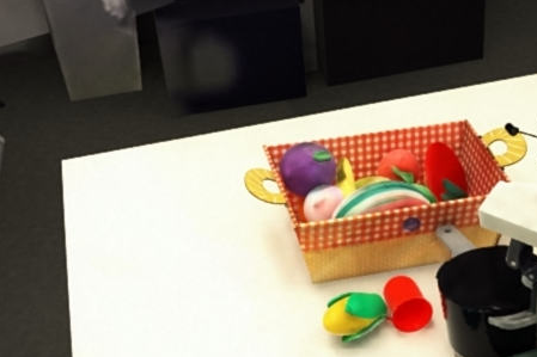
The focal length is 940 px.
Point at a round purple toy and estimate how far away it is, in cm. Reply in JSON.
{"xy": [304, 167], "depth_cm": 111.5}
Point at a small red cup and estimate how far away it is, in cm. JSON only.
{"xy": [396, 299], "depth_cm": 100.8}
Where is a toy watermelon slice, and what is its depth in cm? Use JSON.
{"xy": [383, 199], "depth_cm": 104.7}
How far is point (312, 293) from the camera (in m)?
1.085
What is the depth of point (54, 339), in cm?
221.2
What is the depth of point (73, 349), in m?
1.029
